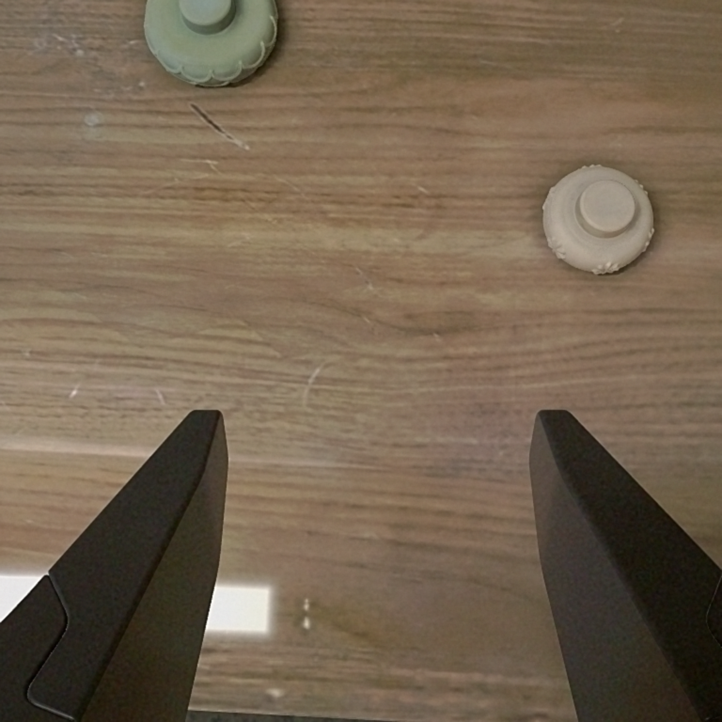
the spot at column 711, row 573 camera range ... 8.7 cm.
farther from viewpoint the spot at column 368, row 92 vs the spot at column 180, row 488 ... The spot at column 368, row 92.
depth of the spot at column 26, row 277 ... 41.5 cm.
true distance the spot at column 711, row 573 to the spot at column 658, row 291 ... 34.8 cm.
